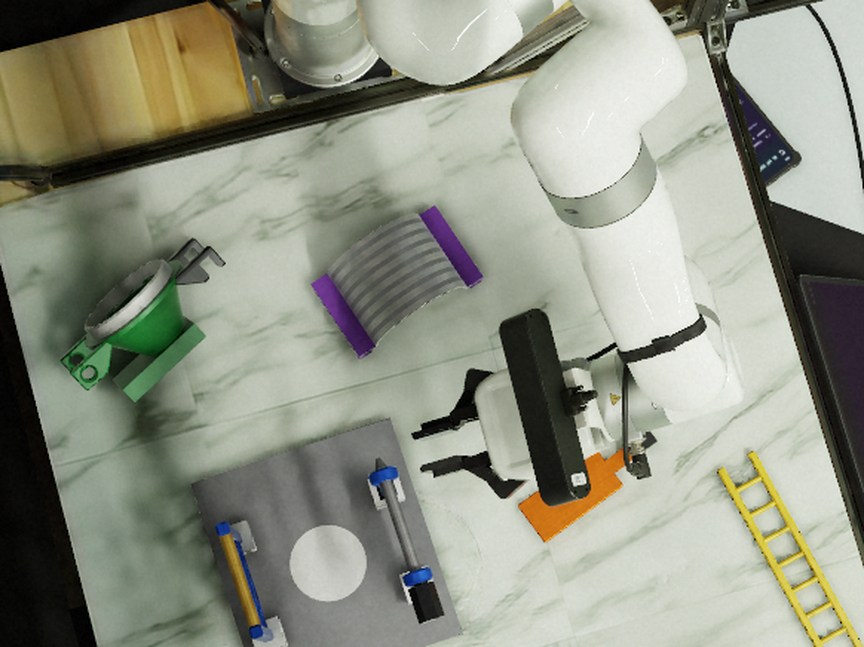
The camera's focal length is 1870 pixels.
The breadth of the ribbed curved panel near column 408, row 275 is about 0.09 m.
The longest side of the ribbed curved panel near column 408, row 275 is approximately 0.15 m.
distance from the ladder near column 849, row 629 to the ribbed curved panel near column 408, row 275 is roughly 0.57 m
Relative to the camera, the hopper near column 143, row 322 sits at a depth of 1.81 m.
